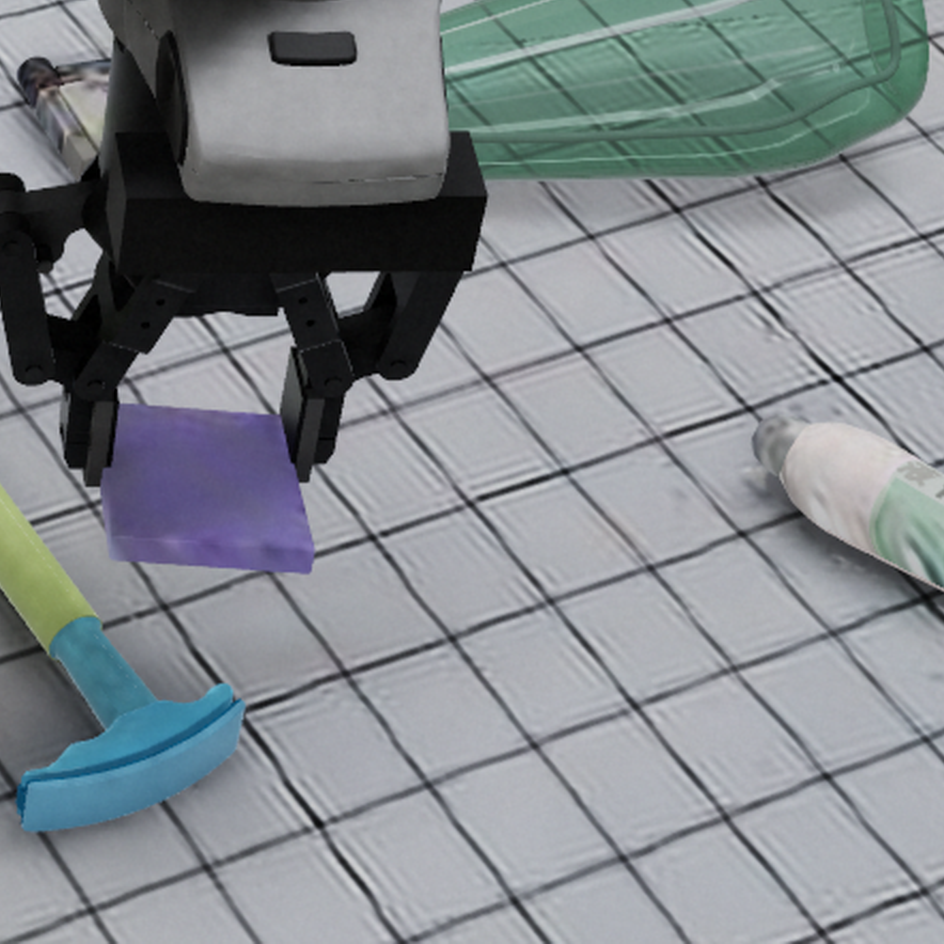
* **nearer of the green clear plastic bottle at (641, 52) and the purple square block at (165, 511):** the purple square block
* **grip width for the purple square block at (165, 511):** 2 in
